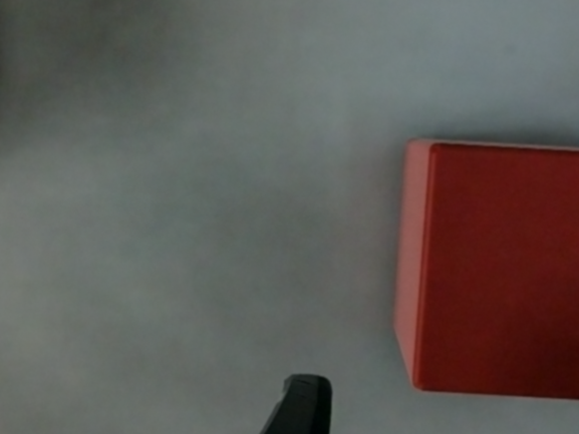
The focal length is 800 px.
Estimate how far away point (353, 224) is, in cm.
20.2
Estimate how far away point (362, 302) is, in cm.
20.5
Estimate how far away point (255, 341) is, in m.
0.207
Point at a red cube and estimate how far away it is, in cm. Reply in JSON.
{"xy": [569, 238], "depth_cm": 15.2}
